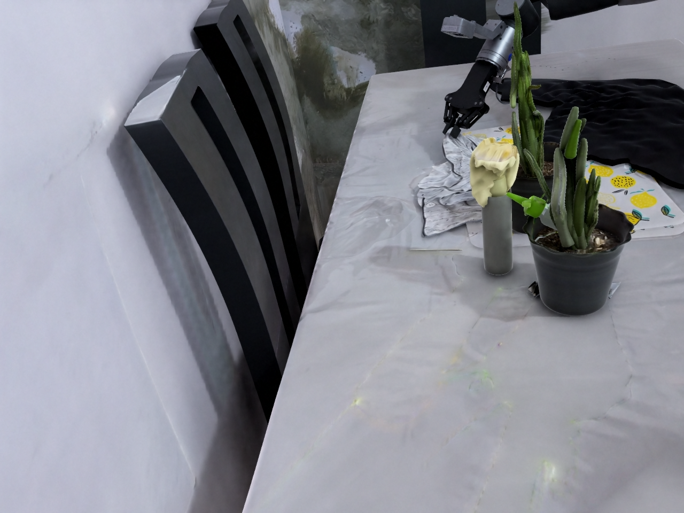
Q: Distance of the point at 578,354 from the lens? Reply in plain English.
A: Roughly 0.685 meters.
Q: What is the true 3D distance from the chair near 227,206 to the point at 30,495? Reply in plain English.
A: My estimate is 0.380 meters.
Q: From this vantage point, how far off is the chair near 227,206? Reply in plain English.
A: The camera is 0.747 meters from the chair near 227,206.
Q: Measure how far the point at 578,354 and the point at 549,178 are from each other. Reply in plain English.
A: Somewhere around 0.256 meters.
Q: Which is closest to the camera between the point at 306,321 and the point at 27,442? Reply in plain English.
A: The point at 27,442 is closest.
